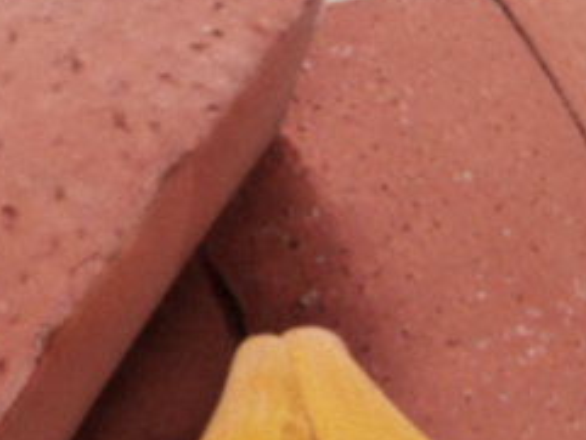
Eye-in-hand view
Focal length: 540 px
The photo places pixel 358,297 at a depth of 112 mm.
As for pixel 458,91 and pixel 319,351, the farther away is pixel 458,91.
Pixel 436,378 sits 110 mm from the camera.
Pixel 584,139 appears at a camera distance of 145 mm.
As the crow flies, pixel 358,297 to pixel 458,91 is 66 mm.
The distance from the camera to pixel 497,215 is 128 mm.
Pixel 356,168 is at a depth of 122 mm.
